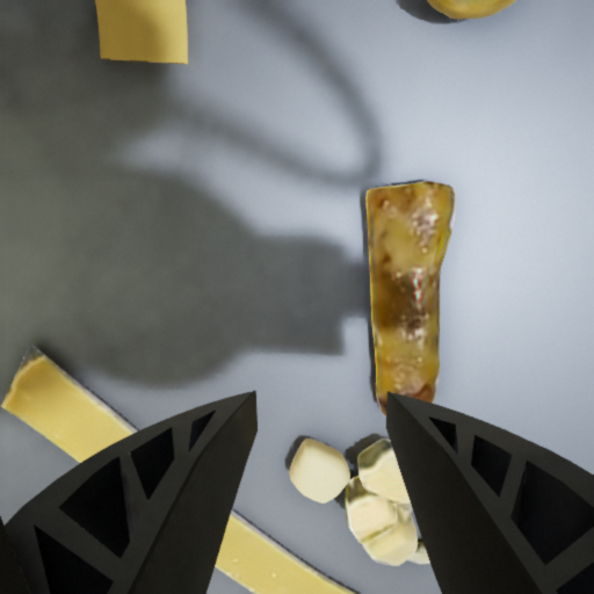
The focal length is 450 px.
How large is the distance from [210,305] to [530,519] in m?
0.120

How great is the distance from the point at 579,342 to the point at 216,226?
0.137 meters

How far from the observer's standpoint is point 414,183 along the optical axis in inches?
5.78

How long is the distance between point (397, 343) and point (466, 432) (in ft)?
0.228

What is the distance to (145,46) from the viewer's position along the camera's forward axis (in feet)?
0.460

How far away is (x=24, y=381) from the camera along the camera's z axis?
17.6cm

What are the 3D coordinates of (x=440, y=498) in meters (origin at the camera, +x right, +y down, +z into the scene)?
(0.025, 0.035, 0.079)

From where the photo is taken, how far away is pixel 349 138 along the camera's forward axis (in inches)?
5.83

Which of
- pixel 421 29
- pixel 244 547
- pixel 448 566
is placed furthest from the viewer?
pixel 244 547

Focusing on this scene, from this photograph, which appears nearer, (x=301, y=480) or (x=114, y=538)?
(x=114, y=538)

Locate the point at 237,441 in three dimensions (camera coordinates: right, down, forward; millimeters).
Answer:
(-13, 32, 100)

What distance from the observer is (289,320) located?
167 mm

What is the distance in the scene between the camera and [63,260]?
6.46 inches

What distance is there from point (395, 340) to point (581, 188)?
7.9cm

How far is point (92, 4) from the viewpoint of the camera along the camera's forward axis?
140 millimetres

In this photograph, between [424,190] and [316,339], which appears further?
[316,339]

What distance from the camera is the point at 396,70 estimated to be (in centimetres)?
14.2
